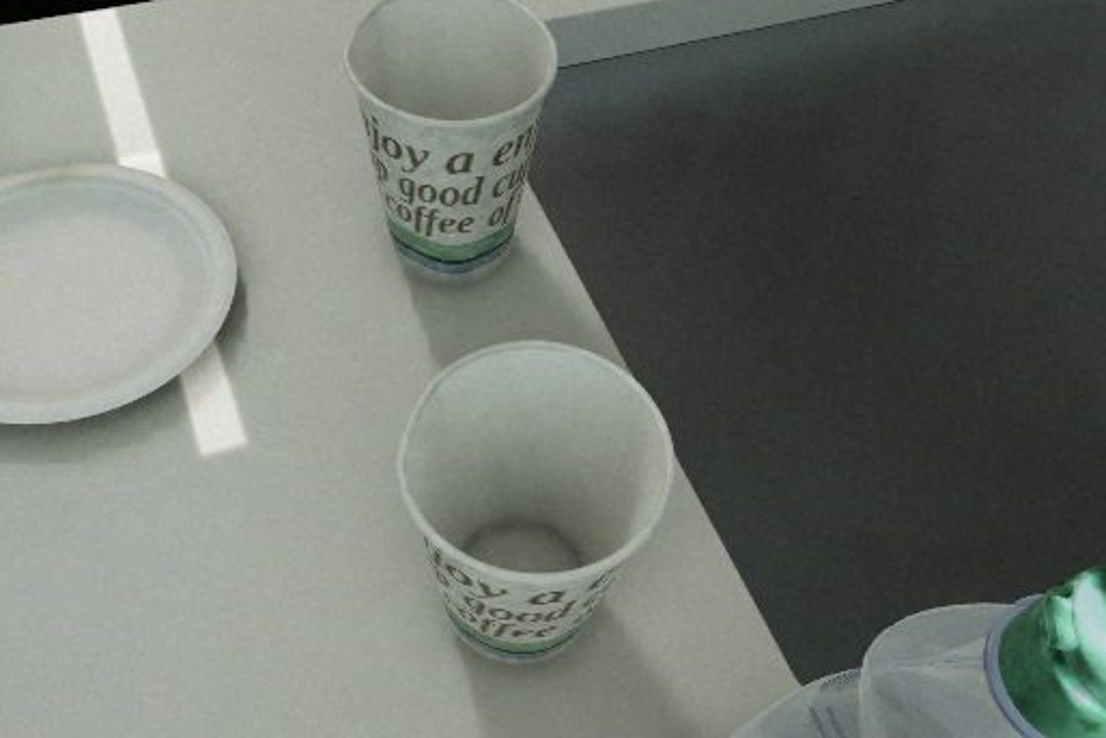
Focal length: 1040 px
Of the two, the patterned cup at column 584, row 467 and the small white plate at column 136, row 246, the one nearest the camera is the patterned cup.
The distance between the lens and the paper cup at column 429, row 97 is 49.0 centimeters.
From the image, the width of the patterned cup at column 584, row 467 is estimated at 8.4 centimeters.
